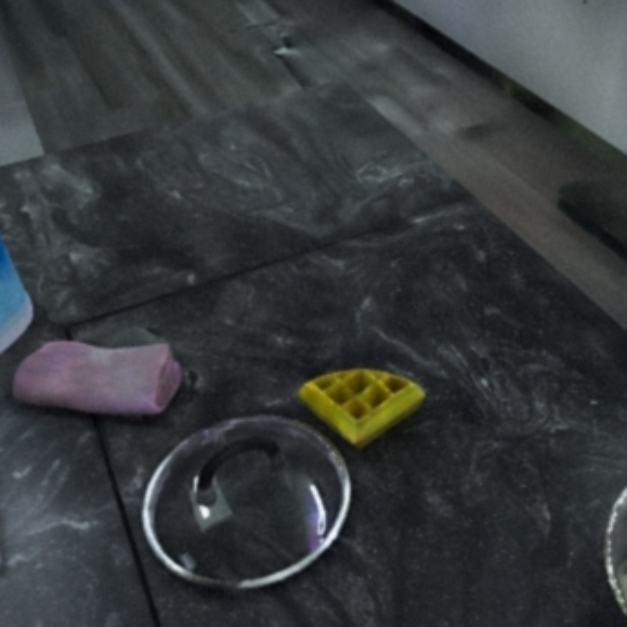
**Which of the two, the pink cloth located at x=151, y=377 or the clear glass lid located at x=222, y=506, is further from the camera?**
pink cloth

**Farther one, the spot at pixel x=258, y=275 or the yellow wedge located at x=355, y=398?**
spot at pixel x=258, y=275

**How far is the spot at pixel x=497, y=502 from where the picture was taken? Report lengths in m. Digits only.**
0.60

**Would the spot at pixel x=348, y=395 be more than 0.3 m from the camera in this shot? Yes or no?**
yes

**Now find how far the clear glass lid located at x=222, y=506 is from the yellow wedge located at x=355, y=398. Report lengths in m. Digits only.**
0.15

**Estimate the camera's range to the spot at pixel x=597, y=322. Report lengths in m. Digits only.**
0.75

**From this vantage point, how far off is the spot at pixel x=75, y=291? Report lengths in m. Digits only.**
0.87

